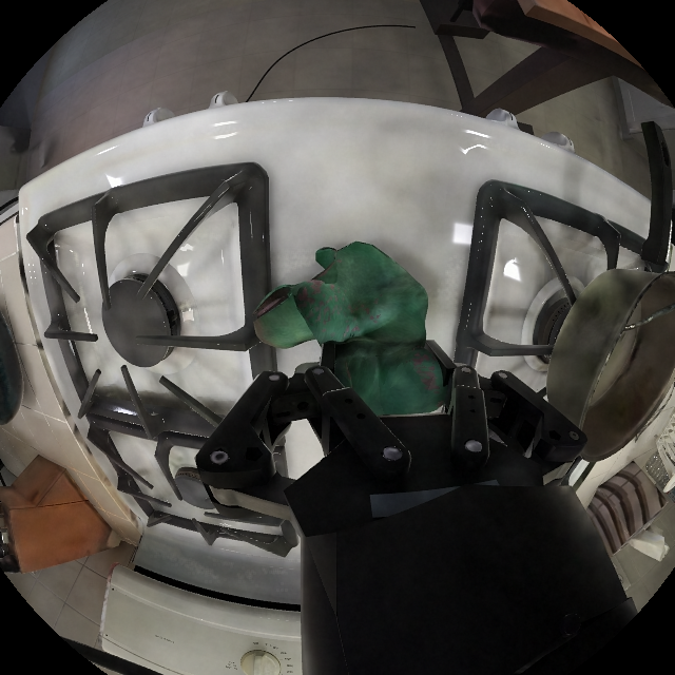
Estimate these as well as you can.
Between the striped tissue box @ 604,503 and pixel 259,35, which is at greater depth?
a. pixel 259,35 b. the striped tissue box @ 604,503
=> a.
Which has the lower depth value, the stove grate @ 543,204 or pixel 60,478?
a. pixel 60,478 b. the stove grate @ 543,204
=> b.
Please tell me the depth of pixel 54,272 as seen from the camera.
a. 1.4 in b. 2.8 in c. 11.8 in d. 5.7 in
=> d.
